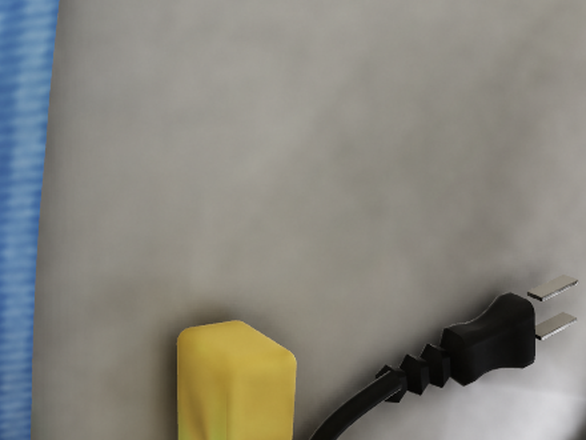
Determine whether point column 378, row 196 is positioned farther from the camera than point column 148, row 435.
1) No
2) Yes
2

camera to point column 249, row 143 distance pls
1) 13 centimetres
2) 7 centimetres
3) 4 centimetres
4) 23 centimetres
1

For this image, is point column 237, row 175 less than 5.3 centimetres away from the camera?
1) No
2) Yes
1

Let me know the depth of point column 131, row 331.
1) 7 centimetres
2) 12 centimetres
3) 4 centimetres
2

